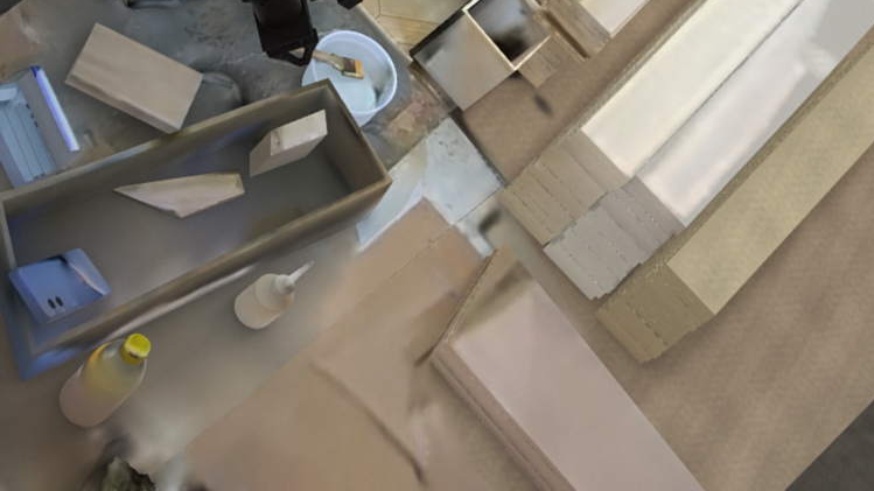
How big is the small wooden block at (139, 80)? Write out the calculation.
Actual span ~ 15.1 cm
Opposite edges: (79, 51), (189, 105)
Span in the image = sqrt((189 - 79)**2 + (105 - 51)**2) = 123 px
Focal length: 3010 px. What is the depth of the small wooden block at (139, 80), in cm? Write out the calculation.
Depth = focal length * actual span / span in the image = 3010 * 15.1 / 123 = 369.5 cm
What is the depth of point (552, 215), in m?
3.915
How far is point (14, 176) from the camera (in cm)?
363.5
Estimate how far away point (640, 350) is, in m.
3.944
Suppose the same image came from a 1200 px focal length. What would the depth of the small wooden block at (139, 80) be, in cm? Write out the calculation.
Depth = focal length * actual span / span in the image = 1200 * 15.1 / 123 = 147.3 cm
